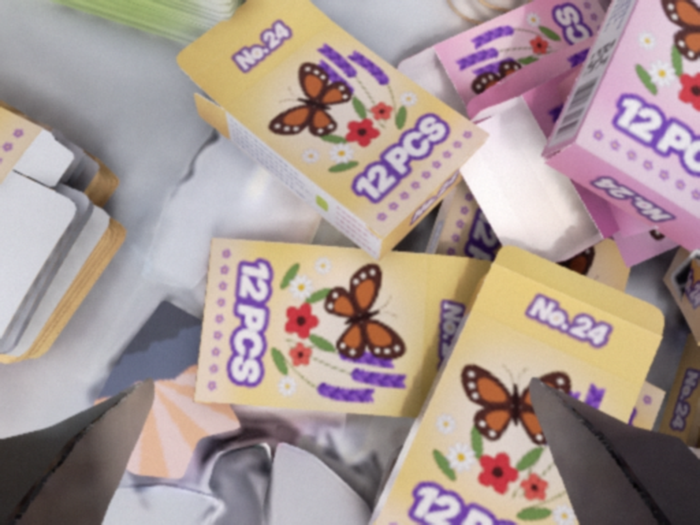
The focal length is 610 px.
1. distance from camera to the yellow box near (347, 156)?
24.2 cm
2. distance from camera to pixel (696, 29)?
20.8 cm
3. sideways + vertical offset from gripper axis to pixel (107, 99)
Left: 10.6 cm, up: 5.4 cm
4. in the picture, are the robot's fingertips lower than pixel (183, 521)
No
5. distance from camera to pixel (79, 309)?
25.5 cm
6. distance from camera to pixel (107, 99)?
26.9 cm
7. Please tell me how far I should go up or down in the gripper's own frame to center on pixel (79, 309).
Down: 3.1 cm
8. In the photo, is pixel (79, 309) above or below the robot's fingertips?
Above
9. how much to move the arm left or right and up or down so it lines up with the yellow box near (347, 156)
Right: 0.1 cm, up: 3.3 cm
